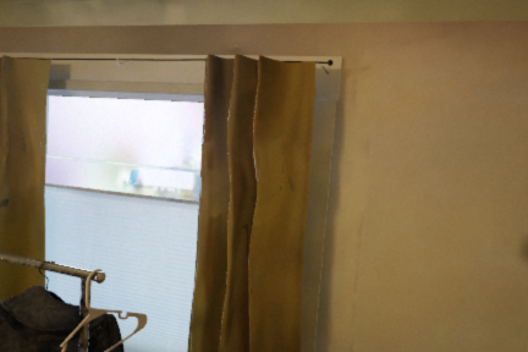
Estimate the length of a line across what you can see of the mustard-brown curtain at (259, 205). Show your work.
Actual size ~ 45.9 cm
Edge pixels: (199, 202), (306, 208)
Apparent size = sqrt((306 - 199)**2 + (208 - 202)**2) = 107 px
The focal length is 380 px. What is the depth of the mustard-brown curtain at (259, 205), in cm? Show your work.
Depth = focal length * actual size / apparent size = 380 * 45.9 / 107 = 163.0 cm
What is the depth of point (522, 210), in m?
1.526
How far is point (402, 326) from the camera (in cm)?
168.1
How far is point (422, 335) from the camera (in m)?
1.660
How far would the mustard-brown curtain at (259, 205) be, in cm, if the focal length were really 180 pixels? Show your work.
Depth = focal length * actual size / apparent size = 180 * 45.9 / 107 = 77.2 cm
